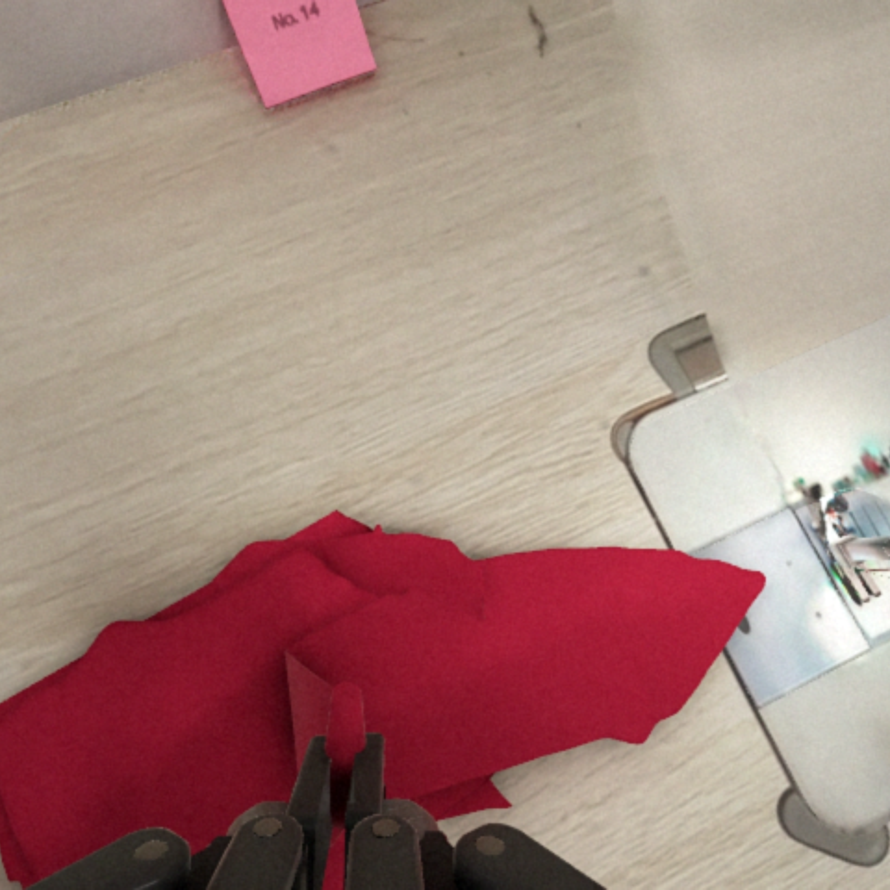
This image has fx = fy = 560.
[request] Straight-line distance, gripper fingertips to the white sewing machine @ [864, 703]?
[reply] 0.214 metres.
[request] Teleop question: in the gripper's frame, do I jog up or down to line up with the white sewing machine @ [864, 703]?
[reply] Down.
